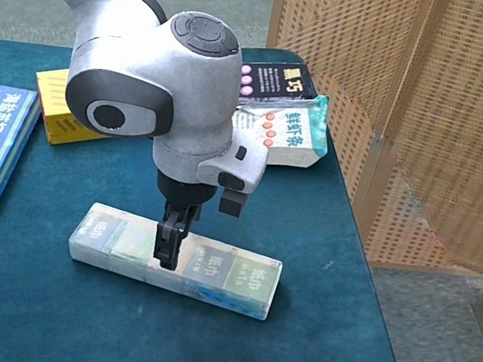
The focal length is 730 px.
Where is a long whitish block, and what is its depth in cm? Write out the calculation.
Position in the image: (250, 283)
Edge pixels: (76, 228), (274, 291)
Size in the image = √((274 - 76)² + (291 - 228)²) = 208 px
Real size ≈ 28.3 cm
Distance from the camera = focal length × real size / size in the image = 730 × 28.3 / 208 = 99.3 cm
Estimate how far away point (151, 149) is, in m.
1.162
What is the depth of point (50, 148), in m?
1.138
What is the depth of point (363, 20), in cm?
148.2
